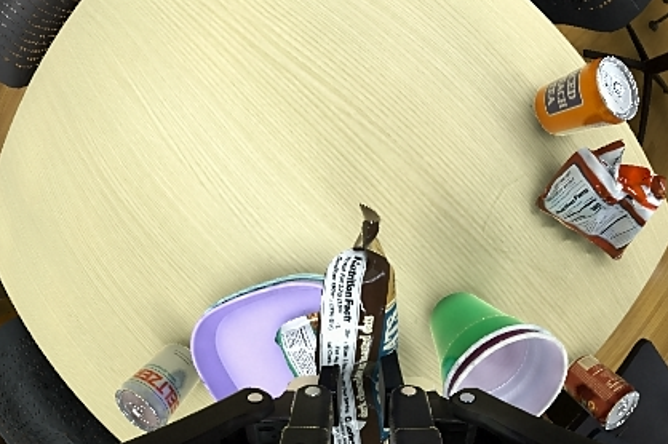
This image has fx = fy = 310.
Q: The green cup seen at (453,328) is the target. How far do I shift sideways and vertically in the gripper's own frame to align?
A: Right: 7.1 cm, then down: 2.7 cm
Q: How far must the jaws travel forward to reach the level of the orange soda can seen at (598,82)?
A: 4.7 cm
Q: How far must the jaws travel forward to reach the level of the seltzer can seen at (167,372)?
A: 9.4 cm
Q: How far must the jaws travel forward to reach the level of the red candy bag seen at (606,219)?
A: 11.0 cm
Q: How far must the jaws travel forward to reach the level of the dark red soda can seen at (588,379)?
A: 11.5 cm
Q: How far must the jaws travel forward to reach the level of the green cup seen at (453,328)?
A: 8.5 cm
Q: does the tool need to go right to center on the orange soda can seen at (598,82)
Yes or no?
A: Yes
